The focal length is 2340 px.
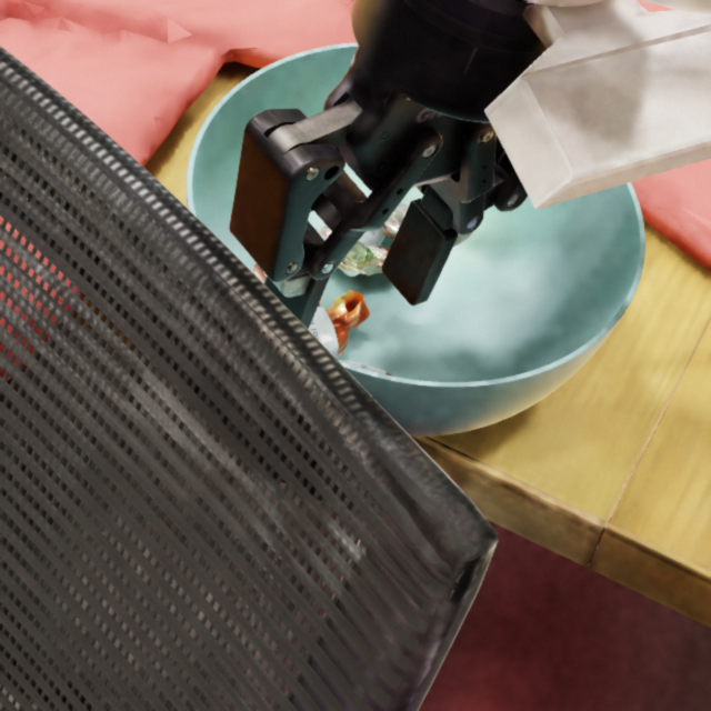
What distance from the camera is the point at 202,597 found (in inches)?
27.57

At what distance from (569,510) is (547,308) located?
87 mm

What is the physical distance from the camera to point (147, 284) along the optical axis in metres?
0.702

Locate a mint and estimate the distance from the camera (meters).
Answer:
(352,259), 0.896 meters

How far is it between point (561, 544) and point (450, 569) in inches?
10.35

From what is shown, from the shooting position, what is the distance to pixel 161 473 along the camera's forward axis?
0.705 meters

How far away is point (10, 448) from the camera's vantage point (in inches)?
29.63

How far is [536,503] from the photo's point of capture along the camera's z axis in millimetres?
865

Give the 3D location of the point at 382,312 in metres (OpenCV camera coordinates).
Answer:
(0.010, -0.016, 0.902)

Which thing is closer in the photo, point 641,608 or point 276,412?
point 276,412

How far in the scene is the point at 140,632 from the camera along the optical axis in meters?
0.725

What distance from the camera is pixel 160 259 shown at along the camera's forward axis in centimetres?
69.2

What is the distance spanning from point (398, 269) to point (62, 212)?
0.632 feet

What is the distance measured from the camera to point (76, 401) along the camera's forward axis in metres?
0.727

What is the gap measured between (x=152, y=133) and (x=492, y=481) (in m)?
0.195

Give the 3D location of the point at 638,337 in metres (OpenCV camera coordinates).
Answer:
(0.111, -0.007, 0.920)

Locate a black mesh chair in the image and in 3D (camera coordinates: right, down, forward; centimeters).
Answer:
(230,350), at (-3.6, -0.1, 67.6)

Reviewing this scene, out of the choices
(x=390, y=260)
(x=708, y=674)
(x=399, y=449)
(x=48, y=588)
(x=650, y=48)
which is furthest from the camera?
(x=708, y=674)

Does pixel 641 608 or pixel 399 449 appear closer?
pixel 399 449
